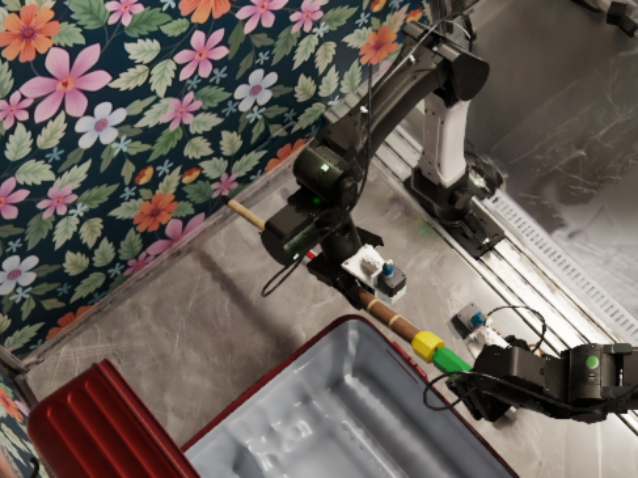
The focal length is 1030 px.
<question>Looking at this photo, would you say the brown rod seen at (388, 318) is nearer to the camera than the spot at (527, 182)? Reply YES or NO.</question>
<answer>YES</answer>
<question>Nearer to camera: the spot at (228, 172), or the spot at (56, 195)?</question>
<answer>the spot at (56, 195)</answer>
<question>How far is it from the brown rod seen at (388, 318) over to the spot at (100, 197)? No need to be exact.</question>
<answer>0.5 m</answer>
<question>how far away is the spot at (100, 197) from the camera in this shot
No need to be exact.</question>
<answer>1.7 m</answer>
<question>What's the camera depth reading for the spot at (562, 330)? No need to be exact.</question>
<answer>1.6 m</answer>
